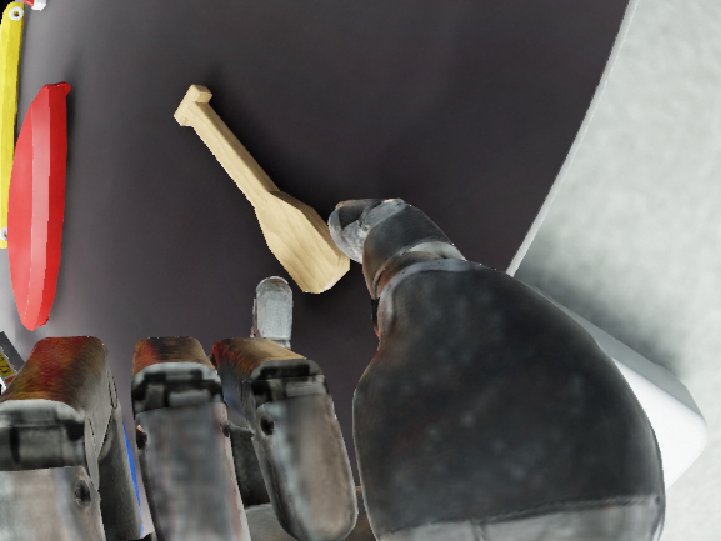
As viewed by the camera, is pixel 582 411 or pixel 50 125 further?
pixel 50 125

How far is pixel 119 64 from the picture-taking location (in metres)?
0.199

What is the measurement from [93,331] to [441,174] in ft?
0.946

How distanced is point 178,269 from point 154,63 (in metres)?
0.119

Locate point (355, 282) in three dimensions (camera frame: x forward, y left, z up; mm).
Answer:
(158, 2, -5)

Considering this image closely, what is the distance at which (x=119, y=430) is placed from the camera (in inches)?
2.61

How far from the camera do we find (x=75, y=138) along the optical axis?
234 millimetres

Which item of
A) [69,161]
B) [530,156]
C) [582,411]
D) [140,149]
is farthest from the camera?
[69,161]

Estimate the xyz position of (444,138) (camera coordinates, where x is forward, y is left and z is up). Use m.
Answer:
(0.132, -0.029, 0.046)

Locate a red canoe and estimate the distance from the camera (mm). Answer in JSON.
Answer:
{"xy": [26, 201], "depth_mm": 229}

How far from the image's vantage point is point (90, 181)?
9.12 inches

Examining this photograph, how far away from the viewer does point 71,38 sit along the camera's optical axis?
22.2 cm

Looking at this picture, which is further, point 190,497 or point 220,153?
point 220,153

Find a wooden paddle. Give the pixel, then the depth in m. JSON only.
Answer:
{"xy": [306, 241], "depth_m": 0.151}

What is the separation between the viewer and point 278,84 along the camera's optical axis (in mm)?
155

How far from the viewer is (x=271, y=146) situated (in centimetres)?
16.2

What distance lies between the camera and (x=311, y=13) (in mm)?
141

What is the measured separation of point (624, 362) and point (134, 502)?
0.731m

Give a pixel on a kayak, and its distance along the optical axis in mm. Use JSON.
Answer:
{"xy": [5, 106], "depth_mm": 268}
